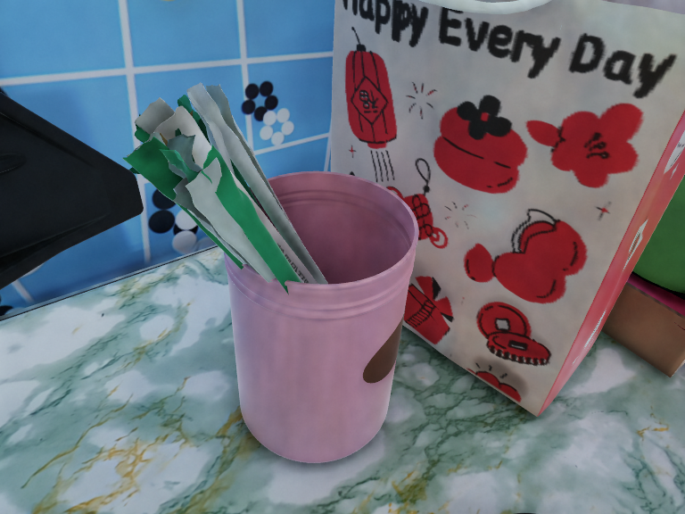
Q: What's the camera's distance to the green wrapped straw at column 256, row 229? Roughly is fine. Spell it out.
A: Twenty centimetres.
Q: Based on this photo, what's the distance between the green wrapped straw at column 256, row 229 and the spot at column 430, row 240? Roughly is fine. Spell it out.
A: Eighteen centimetres.
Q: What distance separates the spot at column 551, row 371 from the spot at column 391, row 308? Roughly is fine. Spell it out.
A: Fourteen centimetres.
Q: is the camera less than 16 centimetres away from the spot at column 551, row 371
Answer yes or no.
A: No.
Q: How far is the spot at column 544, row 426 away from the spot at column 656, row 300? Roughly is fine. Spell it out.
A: Thirteen centimetres.
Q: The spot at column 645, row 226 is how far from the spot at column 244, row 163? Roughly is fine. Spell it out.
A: Twenty-five centimetres.
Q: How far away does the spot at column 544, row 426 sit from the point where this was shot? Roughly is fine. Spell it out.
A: Thirty-five centimetres.
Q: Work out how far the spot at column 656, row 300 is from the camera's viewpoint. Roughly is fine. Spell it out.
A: Thirty-eight centimetres.
